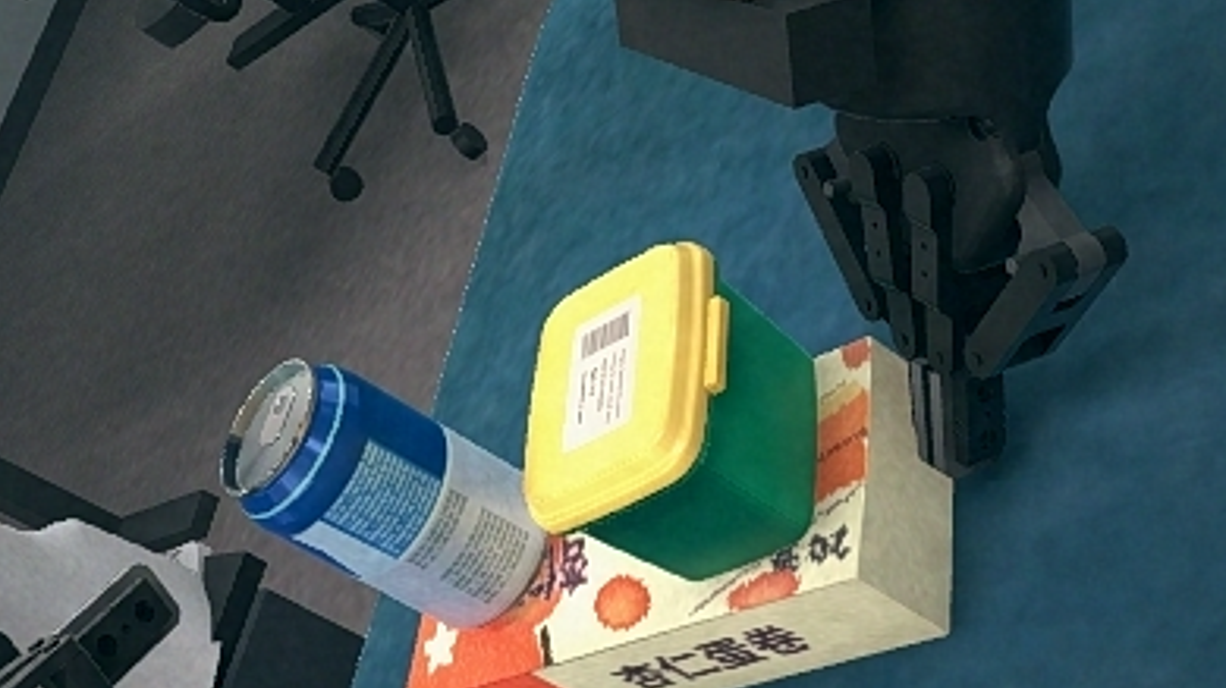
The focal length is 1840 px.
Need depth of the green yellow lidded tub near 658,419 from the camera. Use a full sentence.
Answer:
The camera is separated from the green yellow lidded tub near 658,419 by 543 millimetres.
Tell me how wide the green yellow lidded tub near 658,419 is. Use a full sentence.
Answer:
Width-wise, the green yellow lidded tub near 658,419 comes in at 91 millimetres.
